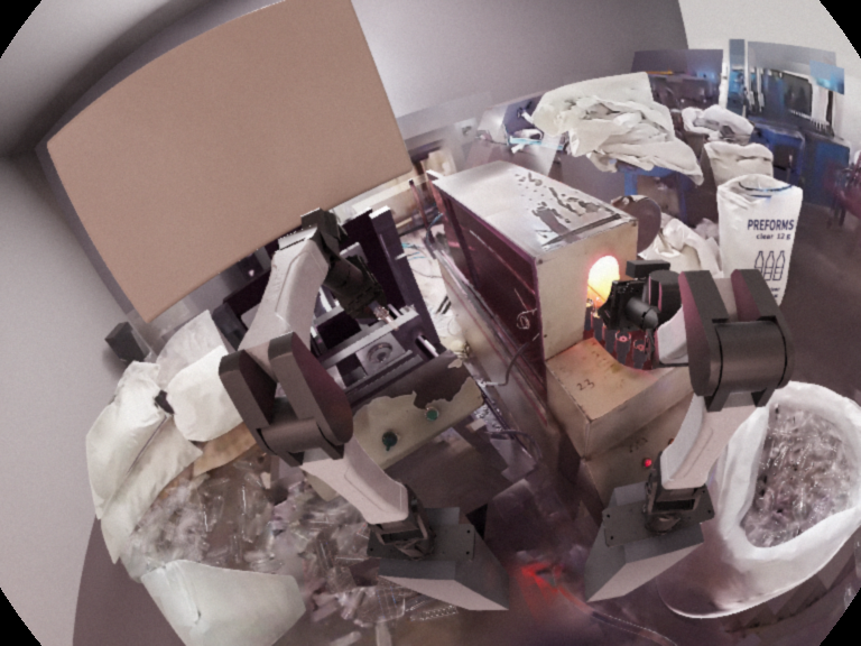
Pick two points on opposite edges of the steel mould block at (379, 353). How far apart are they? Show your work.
Actual size ≈ 10.0 cm
Edges: (362, 364), (397, 342)
Size in pixels = √((397 - 362)² + (364 - 342)²) = 41 px
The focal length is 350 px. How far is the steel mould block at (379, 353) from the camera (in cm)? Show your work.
Depth = focal length × actual size / size in pixels = 350 × 10.0 / 41 = 85.4 cm
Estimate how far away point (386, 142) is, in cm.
63.8
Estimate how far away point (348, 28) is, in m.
0.489
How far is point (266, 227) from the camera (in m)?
0.602
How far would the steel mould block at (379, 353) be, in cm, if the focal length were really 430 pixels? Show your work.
Depth = focal length × actual size / size in pixels = 430 × 10.0 / 41 = 104.9 cm
